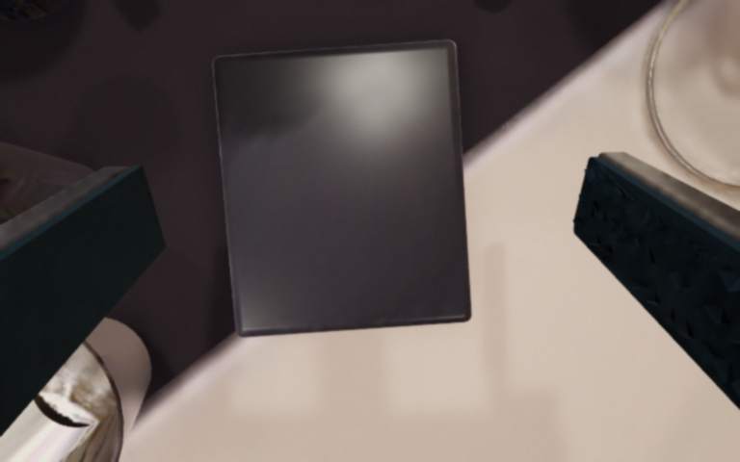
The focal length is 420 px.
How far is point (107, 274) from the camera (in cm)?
7.7
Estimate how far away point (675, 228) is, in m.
0.064
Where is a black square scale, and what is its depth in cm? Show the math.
Pixel: (303, 150)
Opposite edges: (333, 48), (353, 330)
Apparent size = sqrt((353 - 333)**2 + (330 - 48)**2) = 283 px
Real size ~ 10.0 cm
Distance from the camera = focal length * real size / apparent size = 420 * 10.0 / 283 = 14.8 cm
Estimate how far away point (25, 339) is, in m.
0.059
